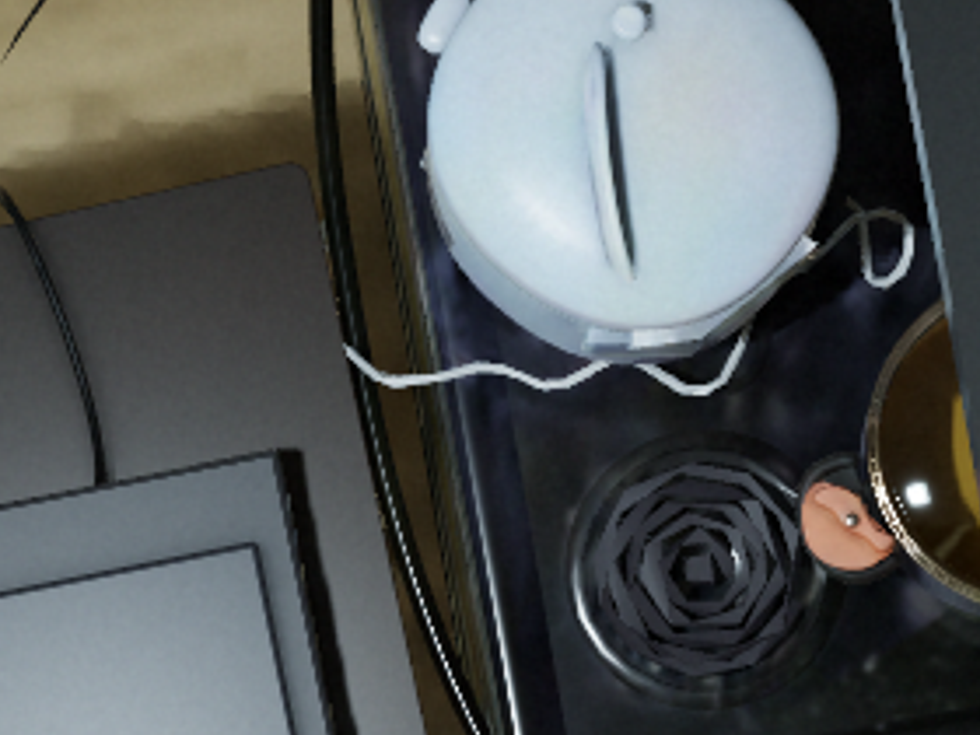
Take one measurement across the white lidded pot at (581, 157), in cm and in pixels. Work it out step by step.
True size ≈ 26.4 cm
Opposite edges: (423, 157), (835, 157)
Apparent size = 835 − 423 = 412 px
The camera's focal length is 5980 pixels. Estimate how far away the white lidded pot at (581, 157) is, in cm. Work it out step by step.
Distance = focal length × true size ÷ apparent size = 5980 × 26.4 ÷ 412 = 383.2 cm
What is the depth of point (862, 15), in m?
4.092
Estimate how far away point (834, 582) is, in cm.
406.0
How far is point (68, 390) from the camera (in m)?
4.117
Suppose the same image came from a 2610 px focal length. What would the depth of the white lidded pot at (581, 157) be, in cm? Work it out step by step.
Distance = focal length × true size ÷ apparent size = 2610 × 26.4 ÷ 412 = 167.2 cm
